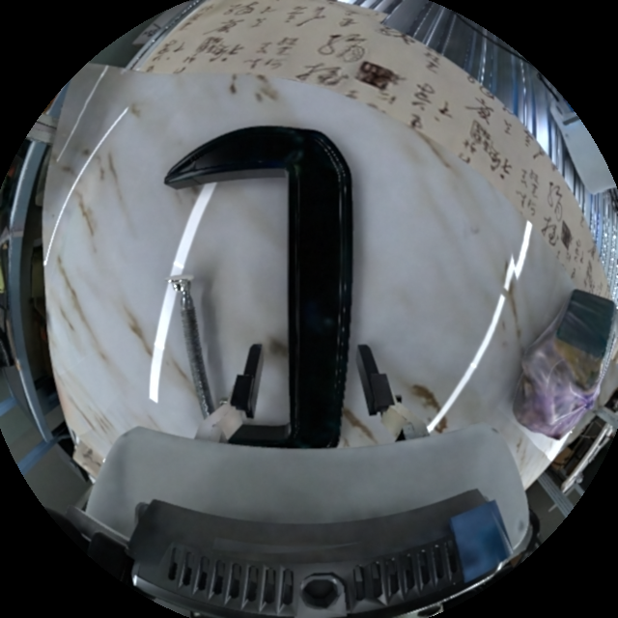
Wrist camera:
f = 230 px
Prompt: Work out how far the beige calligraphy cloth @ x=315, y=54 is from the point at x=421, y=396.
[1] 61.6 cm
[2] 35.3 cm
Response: [2]

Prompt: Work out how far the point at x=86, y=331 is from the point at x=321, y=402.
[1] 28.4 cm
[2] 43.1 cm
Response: [1]

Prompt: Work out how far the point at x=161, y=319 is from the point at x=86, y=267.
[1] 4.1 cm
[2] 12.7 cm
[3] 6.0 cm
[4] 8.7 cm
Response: [2]

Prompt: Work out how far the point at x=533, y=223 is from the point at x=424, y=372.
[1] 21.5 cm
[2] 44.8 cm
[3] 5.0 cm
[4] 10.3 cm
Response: [1]

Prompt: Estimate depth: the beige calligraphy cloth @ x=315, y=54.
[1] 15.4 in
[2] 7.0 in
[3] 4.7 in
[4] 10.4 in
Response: [3]

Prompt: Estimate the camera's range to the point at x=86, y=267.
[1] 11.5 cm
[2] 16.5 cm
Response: [2]

